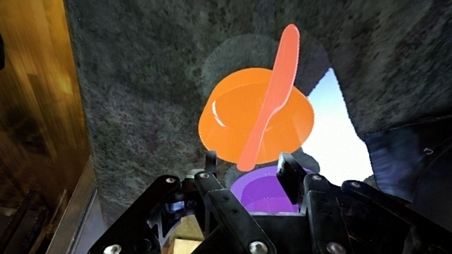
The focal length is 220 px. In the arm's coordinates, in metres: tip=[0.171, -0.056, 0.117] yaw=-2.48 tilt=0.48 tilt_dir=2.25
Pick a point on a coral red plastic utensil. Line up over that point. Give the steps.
Coral red plastic utensil: pixel (285, 51)
Going straight down, the gripper lands at: (235, 84)
Gap right in the picture ≈ 0.027 m
Gap up in the picture ≈ 0.060 m
Picture right, in the arm's axes = (cos(yaw), sin(yaw)) = (cos(-2.48), sin(-2.48)) = (-0.789, -0.614)
Picture up, in the arm's axes = (-sin(yaw), cos(yaw)) = (0.614, -0.789)
Move = gap right × picture right + gap up × picture up = 0.027 × (-0.789, -0.614) + 0.060 × (0.614, -0.789) = (0.016, -0.064) m
Goal = tip + move = (0.171, -0.056) + (0.016, -0.064) = (0.187, -0.120) m
Length of the move = √(0.016² + (-0.064)²) = 0.066 m
Lined up to begin with (within 0.02 m)? 0.066 ≥ 0.02, so no
